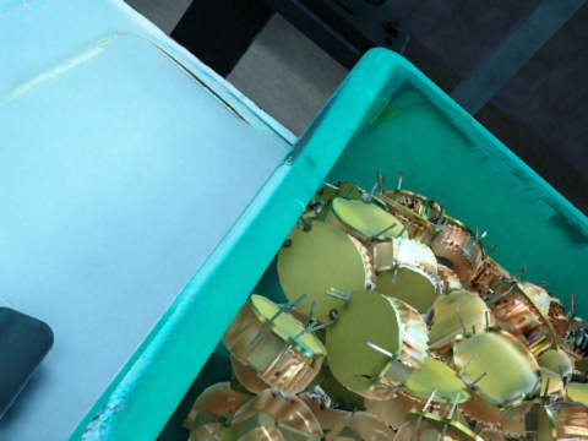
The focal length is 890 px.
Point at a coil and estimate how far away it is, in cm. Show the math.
Position in the image: (387, 338)
Edges: (347, 388), (389, 295)
Apparent span = √((389 - 347)² + (388 - 295)²) = 102 px
Physical span ≈ 3.0 cm
Depth = focal length × physical span / apparent span = 890 × 3.0 / 102 = 26.2 cm
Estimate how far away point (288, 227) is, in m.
0.27
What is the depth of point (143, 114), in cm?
38.6
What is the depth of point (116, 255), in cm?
32.2
